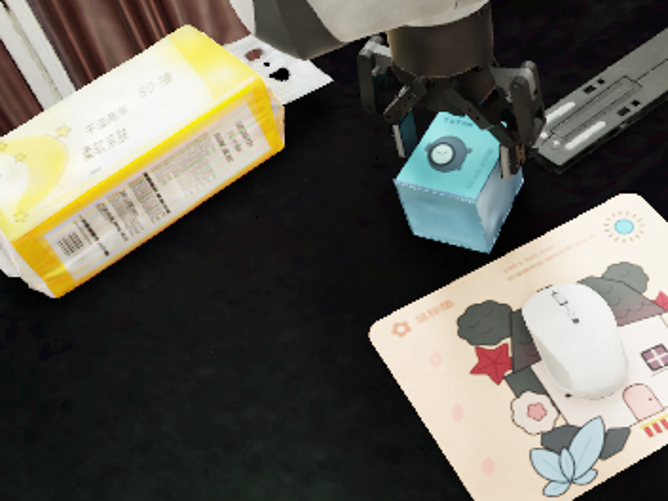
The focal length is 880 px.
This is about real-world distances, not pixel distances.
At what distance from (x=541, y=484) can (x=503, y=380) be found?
0.088 metres

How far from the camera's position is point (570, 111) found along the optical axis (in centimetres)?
79.6

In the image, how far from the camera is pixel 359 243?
0.764 meters

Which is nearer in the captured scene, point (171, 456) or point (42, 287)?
point (171, 456)

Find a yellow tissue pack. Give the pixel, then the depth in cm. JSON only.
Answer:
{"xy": [61, 198], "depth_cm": 75.7}

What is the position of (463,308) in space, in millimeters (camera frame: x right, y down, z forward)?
(104, 46, 693)

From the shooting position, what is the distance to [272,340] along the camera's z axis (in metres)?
0.716

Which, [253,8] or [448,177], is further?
[448,177]

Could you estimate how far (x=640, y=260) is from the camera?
2.247ft

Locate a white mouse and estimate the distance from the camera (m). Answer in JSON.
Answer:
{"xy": [568, 338], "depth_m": 0.618}

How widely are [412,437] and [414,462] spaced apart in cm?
2.0

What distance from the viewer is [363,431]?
2.111 feet

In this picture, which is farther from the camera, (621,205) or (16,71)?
(16,71)

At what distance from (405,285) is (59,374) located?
0.293 metres

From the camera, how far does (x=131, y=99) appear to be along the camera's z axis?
82.3cm

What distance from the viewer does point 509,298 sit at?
689 millimetres

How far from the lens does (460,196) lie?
0.689 metres

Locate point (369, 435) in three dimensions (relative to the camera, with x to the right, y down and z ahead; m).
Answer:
(0.026, 0.136, 0.640)

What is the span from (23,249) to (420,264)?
32.5 centimetres
